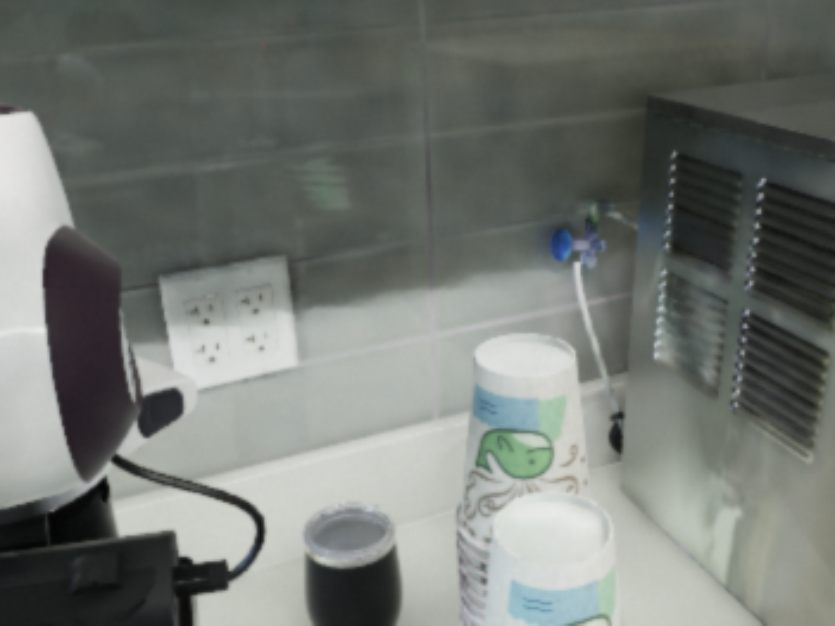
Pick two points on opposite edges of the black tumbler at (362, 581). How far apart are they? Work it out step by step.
True size ≈ 8.3 cm
Endpoints: (304, 581), (402, 581)
Apparent size = 402 - 304 = 98 px
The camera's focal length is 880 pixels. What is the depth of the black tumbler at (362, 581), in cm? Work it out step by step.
Depth = focal length × true size / apparent size = 880 × 8.3 / 98 = 74.5 cm
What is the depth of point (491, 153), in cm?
87.0
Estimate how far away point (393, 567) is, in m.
0.753
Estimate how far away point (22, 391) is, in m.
0.276
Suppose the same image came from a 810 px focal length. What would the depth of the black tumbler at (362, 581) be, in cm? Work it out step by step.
Depth = focal length × true size / apparent size = 810 × 8.3 / 98 = 68.6 cm
